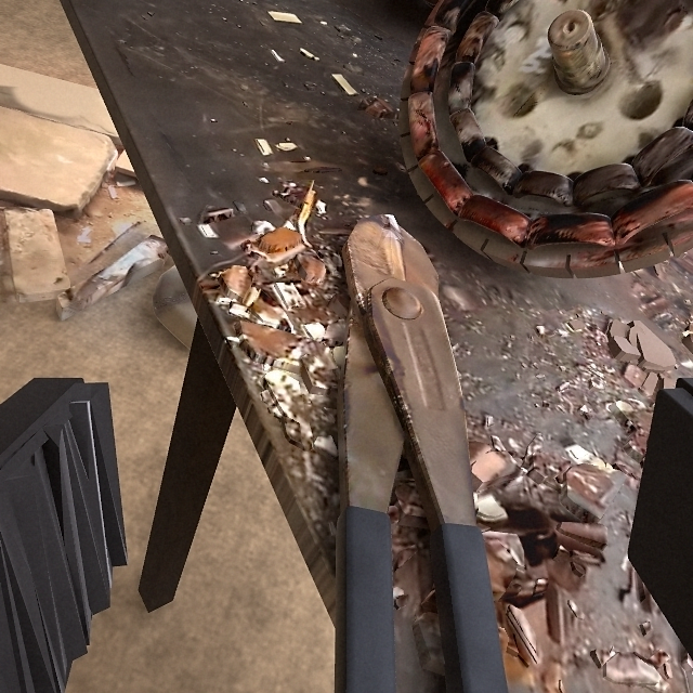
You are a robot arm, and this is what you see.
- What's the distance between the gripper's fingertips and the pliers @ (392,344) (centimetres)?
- 12 cm
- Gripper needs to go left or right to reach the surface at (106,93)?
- left
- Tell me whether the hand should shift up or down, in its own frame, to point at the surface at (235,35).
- up
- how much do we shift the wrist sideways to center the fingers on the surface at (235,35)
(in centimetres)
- left: 7 cm
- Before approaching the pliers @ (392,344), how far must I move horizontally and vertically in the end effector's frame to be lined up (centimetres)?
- right: 1 cm, down: 2 cm
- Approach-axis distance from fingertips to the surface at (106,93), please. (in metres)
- 0.22 m
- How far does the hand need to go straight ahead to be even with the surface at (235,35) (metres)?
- 0.31 m
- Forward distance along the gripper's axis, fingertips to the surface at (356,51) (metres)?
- 0.35 m
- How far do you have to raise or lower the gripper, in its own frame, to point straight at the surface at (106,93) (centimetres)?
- up: 6 cm
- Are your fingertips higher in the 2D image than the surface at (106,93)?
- no
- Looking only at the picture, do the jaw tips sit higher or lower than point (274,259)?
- lower
